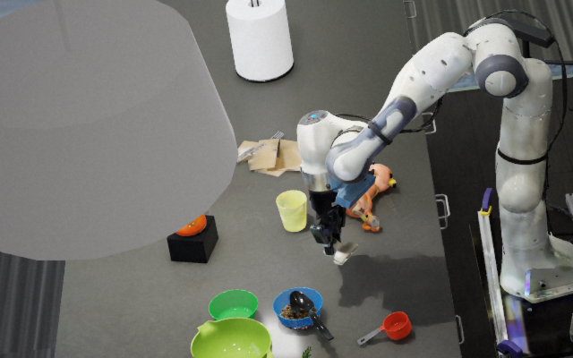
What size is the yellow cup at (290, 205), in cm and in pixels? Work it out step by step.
Physical span ≈ 10.4 cm
Edge pixels: (290, 190), (290, 231)
Span in the image = 231 − 190 = 41 px
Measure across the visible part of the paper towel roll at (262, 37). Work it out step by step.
Physical span ≈ 16.3 cm
Edge pixels: (232, 42), (289, 34)
Span in the image = √((289 − 232)² + (42 − 34)²) = 58 px
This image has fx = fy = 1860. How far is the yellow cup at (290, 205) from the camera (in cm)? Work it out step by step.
Distance = focal length × physical span ÷ span in the image = 1860 × 10.4 ÷ 41 = 471.8 cm
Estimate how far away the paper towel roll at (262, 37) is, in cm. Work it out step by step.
Distance = focal length × physical span ÷ span in the image = 1860 × 16.3 ÷ 58 = 522.7 cm
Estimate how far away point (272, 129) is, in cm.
509.2
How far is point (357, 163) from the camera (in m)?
4.164
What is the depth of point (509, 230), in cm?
438.4
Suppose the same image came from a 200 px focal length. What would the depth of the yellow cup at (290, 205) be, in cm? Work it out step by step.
Distance = focal length × physical span ÷ span in the image = 200 × 10.4 ÷ 41 = 50.7 cm
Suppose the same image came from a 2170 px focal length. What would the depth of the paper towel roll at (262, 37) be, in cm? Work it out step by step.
Distance = focal length × physical span ÷ span in the image = 2170 × 16.3 ÷ 58 = 609.8 cm
